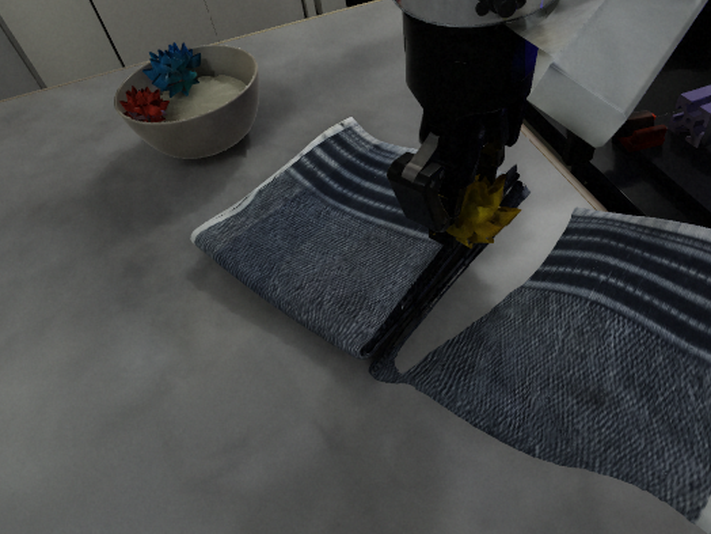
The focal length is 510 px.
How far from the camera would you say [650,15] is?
0.725 ft

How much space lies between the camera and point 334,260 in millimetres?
422

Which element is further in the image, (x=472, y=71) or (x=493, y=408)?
(x=493, y=408)

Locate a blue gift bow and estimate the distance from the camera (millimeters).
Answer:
(164, 75), 547 millimeters

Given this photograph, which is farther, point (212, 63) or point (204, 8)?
point (204, 8)

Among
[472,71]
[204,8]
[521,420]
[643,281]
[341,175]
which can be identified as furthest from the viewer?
[204,8]

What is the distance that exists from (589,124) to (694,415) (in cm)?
21.2

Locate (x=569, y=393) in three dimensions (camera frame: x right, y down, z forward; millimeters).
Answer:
(138, 81, 331)

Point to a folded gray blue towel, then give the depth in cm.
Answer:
[653,392], 32.3 cm

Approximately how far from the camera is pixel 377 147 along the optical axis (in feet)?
1.712

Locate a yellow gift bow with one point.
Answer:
(475, 211)

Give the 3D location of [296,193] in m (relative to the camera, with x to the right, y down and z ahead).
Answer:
(-0.055, -0.069, 0.481)

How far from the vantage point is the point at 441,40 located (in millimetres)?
248

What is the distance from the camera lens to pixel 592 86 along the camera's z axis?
19.6 centimetres

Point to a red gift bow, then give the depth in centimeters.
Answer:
[147, 108], 51.9 centimeters

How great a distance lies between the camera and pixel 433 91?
274 mm

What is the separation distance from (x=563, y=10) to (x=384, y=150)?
0.292 m

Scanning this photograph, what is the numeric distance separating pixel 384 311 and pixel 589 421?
15.2 centimetres

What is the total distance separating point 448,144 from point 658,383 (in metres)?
0.202

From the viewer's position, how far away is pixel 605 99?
0.194 meters

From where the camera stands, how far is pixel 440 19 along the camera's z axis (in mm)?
233
